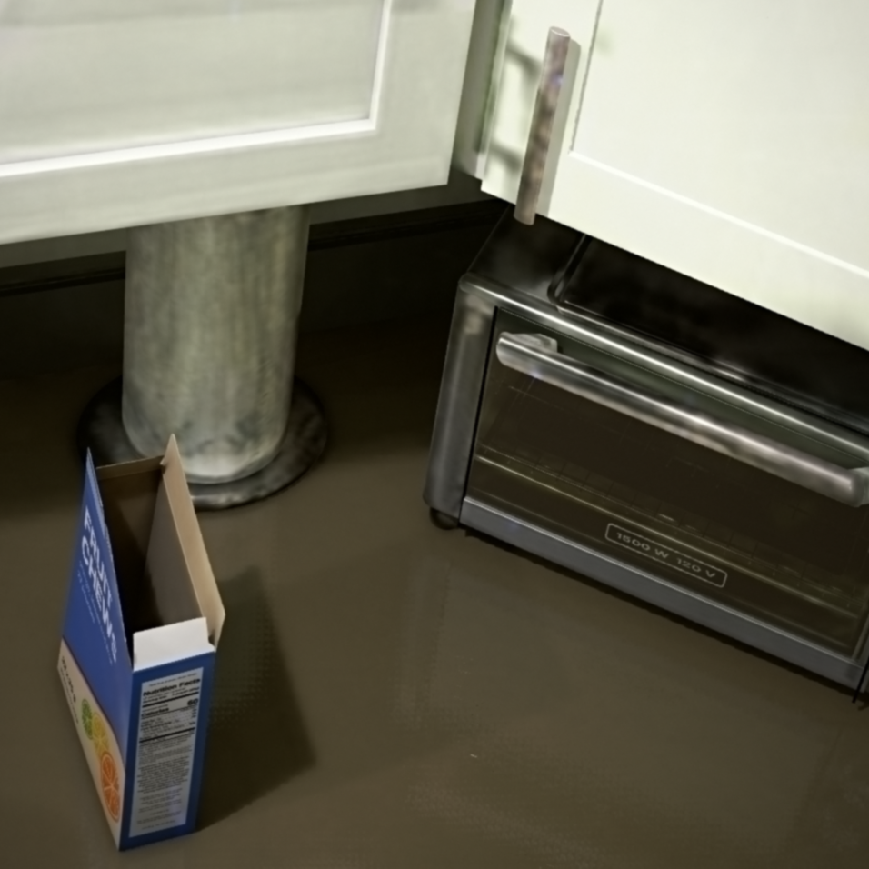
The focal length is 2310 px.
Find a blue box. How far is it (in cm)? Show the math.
Location: (137, 727)
Endpoints: (113, 838), (169, 439)
Apparent span = √((169 - 113)² + (838 - 439)²) = 403 px
True span ≈ 29.2 cm
Distance = focal length · true span / apparent span = 2310 · 29.2 / 403 = 167.4 cm
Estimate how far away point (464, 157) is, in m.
1.534
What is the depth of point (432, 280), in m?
2.049
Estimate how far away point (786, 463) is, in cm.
161.4
